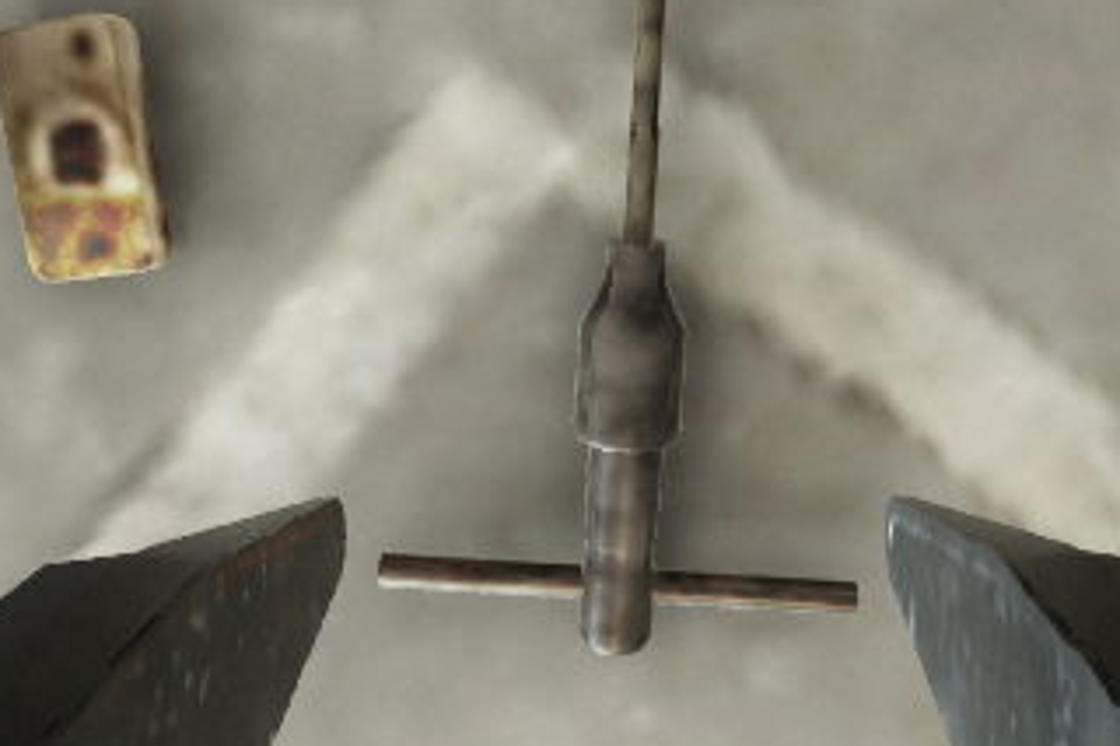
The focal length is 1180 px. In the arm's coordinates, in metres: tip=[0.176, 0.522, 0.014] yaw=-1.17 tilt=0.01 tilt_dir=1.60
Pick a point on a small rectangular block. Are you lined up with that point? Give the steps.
Small rectangular block: pixel (113, 225)
Where the gripper would land: (623, 386)
Offset right in the picture ~ -0.079 m
Offset up in the picture ~ 0.023 m
Picture right, in the arm's axes = (cos(yaw), sin(yaw)) = (cos(-1.17), sin(-1.17)) = (0.390, -0.921)
Picture up, in the arm's axes = (-sin(yaw), cos(yaw)) = (0.921, 0.390)
Move = offset right * picture right + offset up * picture up = -0.079 * (0.390, -0.921) + 0.023 * (0.921, 0.390) = (-0.010, 0.082) m
New position = tip + move = (0.176, 0.522) + (-0.010, 0.082) = (0.166, 0.604) m
Length of the move = sqrt((-0.010)**2 + 0.082**2) = 0.083 m
Lined up (within 0.02 m)? 0.083 >= 0.02, so no
